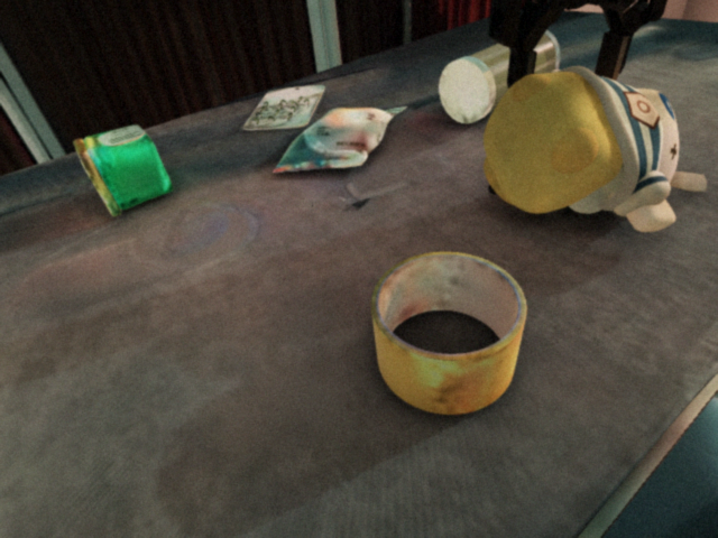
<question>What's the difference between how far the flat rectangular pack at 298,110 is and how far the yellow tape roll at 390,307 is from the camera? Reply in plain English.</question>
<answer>13.8 inches more distance.</answer>
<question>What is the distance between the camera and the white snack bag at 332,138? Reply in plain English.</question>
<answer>Roughly 19.2 inches.</answer>
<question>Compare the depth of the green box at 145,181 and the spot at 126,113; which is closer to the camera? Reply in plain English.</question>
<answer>It's the green box at 145,181.</answer>
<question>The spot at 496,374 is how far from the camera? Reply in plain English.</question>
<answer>8.9 inches, roughly.</answer>
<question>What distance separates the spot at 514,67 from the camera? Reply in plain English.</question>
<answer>Approximately 13.9 inches.</answer>
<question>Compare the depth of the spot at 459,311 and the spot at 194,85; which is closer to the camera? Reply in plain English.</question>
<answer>That would be the spot at 459,311.</answer>
